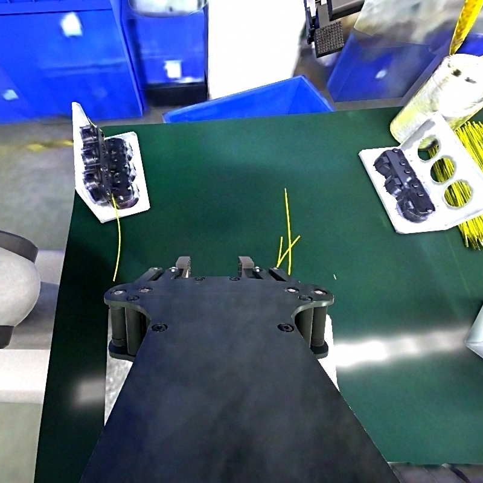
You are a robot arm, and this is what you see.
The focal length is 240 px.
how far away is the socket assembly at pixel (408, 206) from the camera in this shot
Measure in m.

0.391

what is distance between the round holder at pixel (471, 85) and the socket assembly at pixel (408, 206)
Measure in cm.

20.0

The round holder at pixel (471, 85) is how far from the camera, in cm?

36.9

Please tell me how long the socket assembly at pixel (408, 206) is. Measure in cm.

18.5

